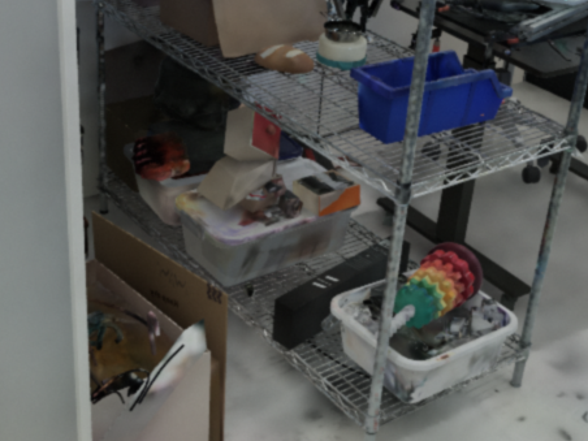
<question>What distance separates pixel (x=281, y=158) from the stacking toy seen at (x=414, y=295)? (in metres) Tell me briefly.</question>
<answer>Straight line: 0.77 m.</answer>
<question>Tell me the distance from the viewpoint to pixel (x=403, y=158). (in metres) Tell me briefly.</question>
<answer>Roughly 1.97 m.</answer>
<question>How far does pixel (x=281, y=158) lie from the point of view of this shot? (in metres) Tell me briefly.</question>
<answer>Roughly 2.94 m.</answer>
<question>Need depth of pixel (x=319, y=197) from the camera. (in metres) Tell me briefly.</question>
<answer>Maybe 2.68 m.</answer>
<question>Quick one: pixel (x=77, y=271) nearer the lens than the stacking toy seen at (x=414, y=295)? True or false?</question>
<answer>true</answer>
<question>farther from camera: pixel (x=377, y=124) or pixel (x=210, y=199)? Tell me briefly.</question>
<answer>It's pixel (x=210, y=199).</answer>
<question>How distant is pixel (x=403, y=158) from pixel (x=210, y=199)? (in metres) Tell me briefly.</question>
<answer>Just about 0.83 m.</answer>
